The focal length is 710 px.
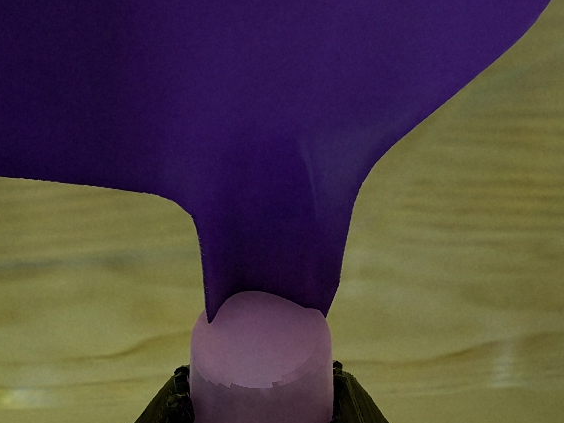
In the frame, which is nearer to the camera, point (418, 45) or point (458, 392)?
point (418, 45)

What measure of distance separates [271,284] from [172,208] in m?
0.153

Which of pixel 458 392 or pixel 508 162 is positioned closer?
pixel 508 162

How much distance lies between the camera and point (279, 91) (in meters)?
0.065

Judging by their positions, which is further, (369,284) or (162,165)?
(369,284)

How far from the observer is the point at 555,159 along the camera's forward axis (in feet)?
0.758

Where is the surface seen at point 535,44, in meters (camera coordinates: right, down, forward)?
(0.073, -0.048, 0.206)

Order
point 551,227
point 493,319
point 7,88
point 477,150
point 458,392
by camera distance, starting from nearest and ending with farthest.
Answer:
point 7,88, point 477,150, point 551,227, point 493,319, point 458,392

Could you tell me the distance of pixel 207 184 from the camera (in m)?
0.068

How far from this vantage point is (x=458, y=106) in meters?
0.217

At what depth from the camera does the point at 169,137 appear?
0.062m

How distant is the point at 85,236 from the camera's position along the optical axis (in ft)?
0.770

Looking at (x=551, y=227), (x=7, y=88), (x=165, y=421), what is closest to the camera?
(x=7, y=88)

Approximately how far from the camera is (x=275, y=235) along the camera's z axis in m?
0.077

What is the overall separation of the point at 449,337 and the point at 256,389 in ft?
0.714

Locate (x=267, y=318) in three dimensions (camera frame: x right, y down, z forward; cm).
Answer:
(-0.2, 1.2, 8.0)

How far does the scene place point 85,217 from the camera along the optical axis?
0.230 meters

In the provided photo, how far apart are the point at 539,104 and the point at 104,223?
0.142m

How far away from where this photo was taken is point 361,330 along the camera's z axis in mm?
272

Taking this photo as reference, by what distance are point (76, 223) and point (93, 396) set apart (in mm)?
87

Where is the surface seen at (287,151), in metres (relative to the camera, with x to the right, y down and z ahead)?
(0.001, -0.006, 0.069)

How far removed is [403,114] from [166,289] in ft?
0.629
